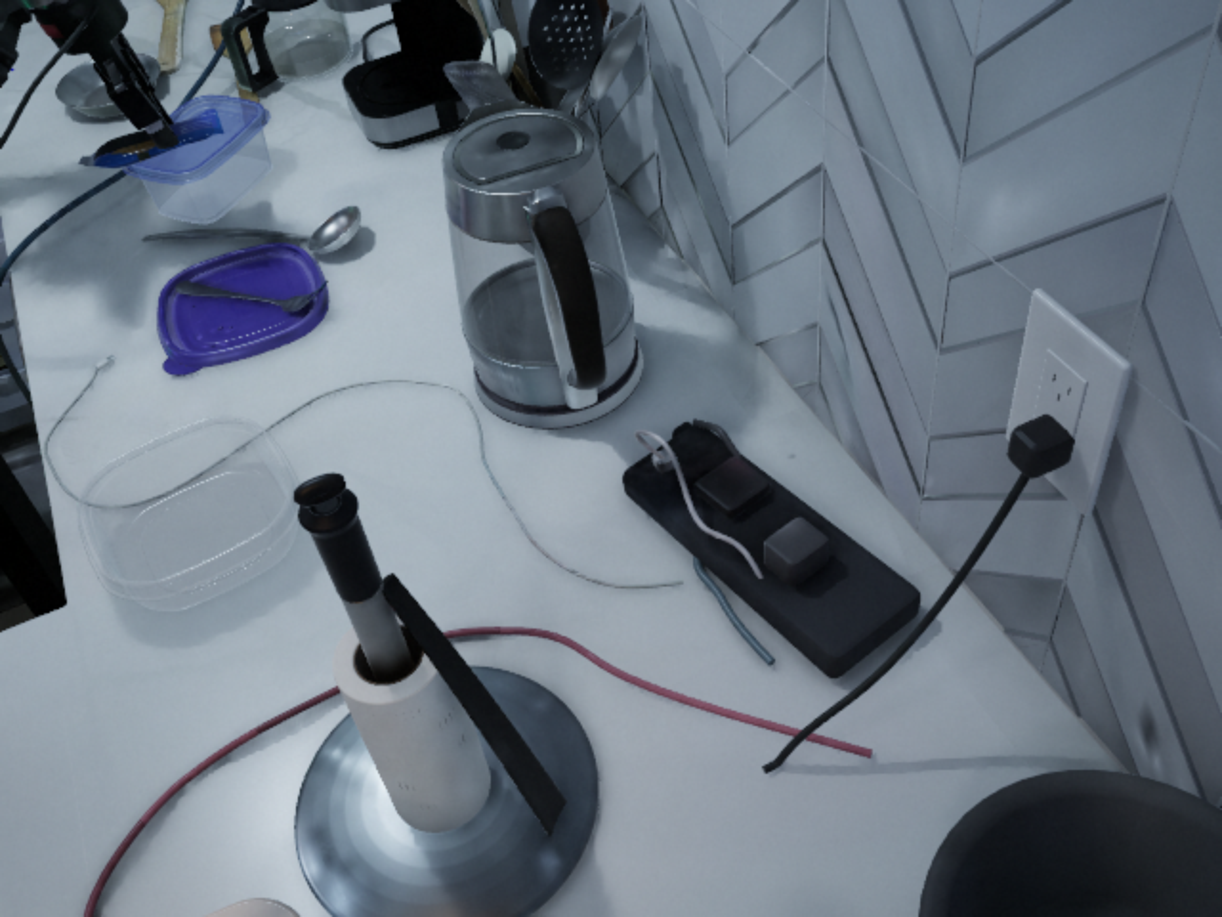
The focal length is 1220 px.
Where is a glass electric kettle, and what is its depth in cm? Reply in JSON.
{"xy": [548, 232], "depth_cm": 91.0}
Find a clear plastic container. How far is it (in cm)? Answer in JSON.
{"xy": [214, 524], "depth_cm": 103.7}
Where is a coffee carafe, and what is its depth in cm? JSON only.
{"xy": [312, 44], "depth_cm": 150.8}
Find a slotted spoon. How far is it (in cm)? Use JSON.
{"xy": [539, 46], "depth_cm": 95.5}
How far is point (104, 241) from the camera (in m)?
1.352
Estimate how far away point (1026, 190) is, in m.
0.663
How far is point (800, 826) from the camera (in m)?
0.799
